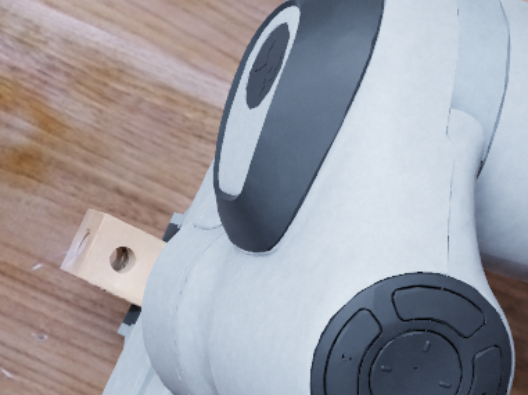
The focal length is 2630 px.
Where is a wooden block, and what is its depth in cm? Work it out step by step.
Location: (100, 229)
Edge pixels: (100, 288), (130, 224)
Span in pixels = sqrt((130 - 100)^2 + (288 - 224)^2) = 71 px
Real span ≈ 3.0 cm
Depth = focal length * real span / span in pixels = 2630 * 3.0 / 71 = 111.1 cm
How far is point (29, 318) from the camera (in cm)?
125.7
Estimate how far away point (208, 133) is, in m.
1.23
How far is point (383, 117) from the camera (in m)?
0.88
